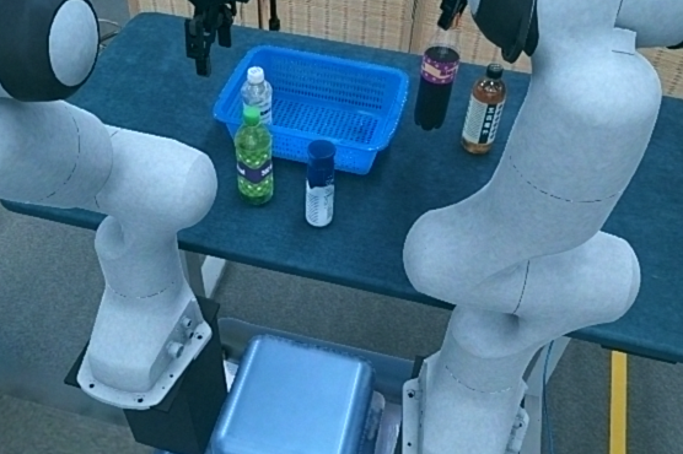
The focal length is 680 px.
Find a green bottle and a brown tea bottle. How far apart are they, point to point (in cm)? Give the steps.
Green bottle: pixel (249, 183), depth ~ 123.5 cm
Brown tea bottle: pixel (480, 115), depth ~ 131.8 cm
Difference across the image ~ 46.3 cm
Depth difference = 131.8 - 123.5 = 8.3 cm
Total distance = sqrt(difference across the image**2 + depth difference**2) = sqrt(46.3**2 + 8.3**2) = 47.0 cm
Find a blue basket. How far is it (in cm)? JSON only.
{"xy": [231, 103], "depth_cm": 136.4}
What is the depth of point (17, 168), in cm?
58.7
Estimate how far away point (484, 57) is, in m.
2.186
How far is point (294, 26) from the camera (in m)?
2.334
